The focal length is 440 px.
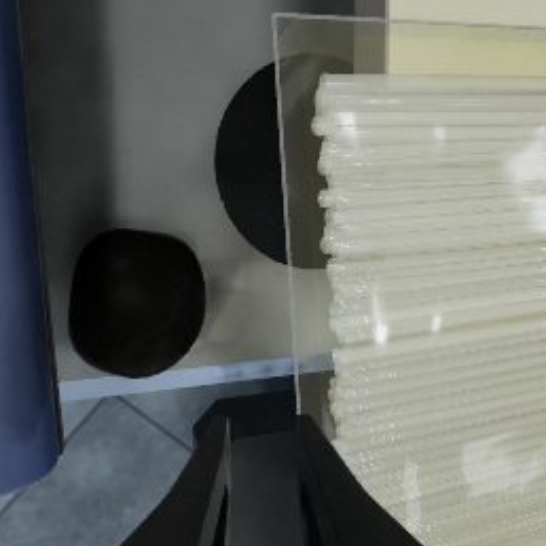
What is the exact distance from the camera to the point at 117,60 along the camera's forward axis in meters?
0.834

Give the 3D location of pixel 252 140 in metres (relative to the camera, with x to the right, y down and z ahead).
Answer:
(-0.047, -0.264, 0.910)

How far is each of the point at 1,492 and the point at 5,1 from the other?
478 millimetres

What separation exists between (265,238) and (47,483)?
29.86 inches

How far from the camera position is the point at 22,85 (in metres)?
0.437

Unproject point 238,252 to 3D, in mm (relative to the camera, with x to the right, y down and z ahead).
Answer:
(-80, -38, 935)

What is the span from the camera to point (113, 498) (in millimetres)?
1010

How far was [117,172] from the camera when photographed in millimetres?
848

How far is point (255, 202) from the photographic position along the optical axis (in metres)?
0.923

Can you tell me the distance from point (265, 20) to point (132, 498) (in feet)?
3.664

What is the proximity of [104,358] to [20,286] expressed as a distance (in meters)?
0.387

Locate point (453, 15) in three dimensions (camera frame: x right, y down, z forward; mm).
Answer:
(65, -93, 170)

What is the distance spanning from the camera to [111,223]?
2.794 ft

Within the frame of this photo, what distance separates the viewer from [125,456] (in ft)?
3.320

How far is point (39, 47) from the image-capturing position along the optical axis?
31.19 inches

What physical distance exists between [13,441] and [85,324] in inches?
13.64

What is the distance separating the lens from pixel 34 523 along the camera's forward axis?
95.9cm
